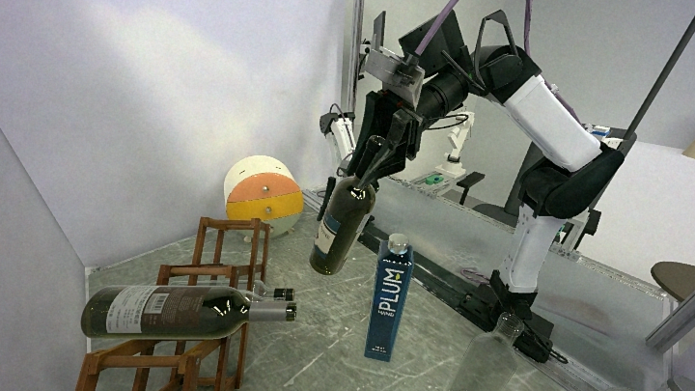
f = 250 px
From this vantage point, how far off is the dark green wine bottle seen at x=136, y=317? -> 34.8 cm
Give the depth of the brown wooden wine rack seen at x=178, y=362 relative to the camera. -> 31.2 cm
How far away from the viewer does pixel x=145, y=191 sit? -> 78.0 cm
Determine the distance from the blue square bottle seen at x=387, y=299 to the dark green wine bottle seen at x=136, y=317. -> 38.2 cm
Depth reading at the round container seen at x=248, y=181? -> 74.9 cm
Camera-to-pixel x=253, y=105 range? -> 91.4 cm
Pixel x=145, y=191 from the clear empty glass bottle seen at x=482, y=368, distance? -> 96.0 cm
